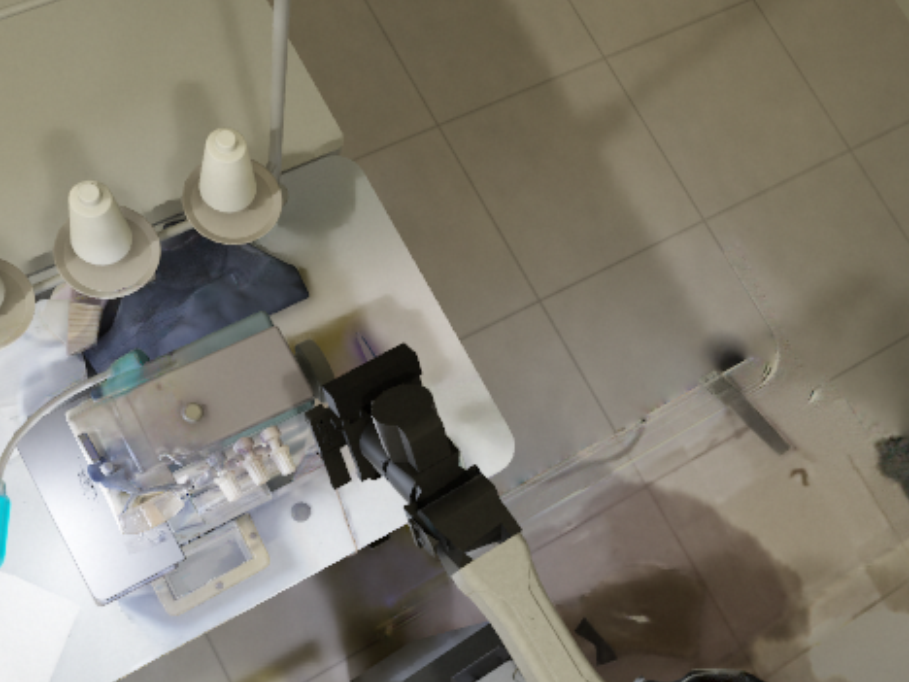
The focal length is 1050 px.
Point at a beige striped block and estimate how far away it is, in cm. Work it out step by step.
Location: (78, 341)
Endpoints: (83, 351), (85, 303)
Apparent span = √((85 - 83)² + (351 - 303)²) = 48 px
Real span ≈ 5.9 cm
Distance from the camera = focal length · real span / apparent span = 1050 · 5.9 / 48 = 129.1 cm
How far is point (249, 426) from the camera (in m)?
1.117
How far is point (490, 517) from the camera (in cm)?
92.1
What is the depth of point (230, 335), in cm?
115.4
